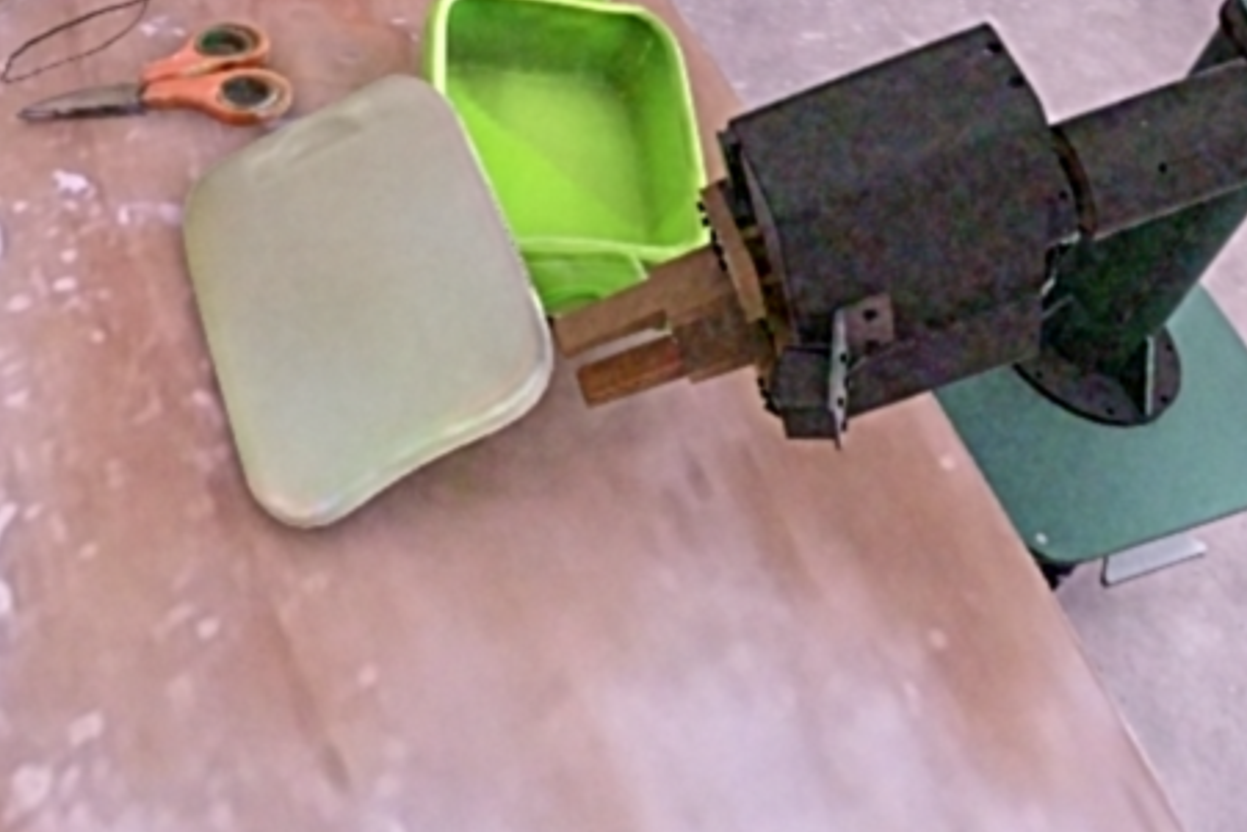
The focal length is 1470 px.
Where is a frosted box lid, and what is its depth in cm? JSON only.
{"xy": [347, 250], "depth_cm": 52.3}
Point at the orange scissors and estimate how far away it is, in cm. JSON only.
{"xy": [203, 78], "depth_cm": 60.2}
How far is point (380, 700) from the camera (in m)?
0.469
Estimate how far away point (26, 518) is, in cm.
47.3
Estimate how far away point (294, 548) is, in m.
0.493
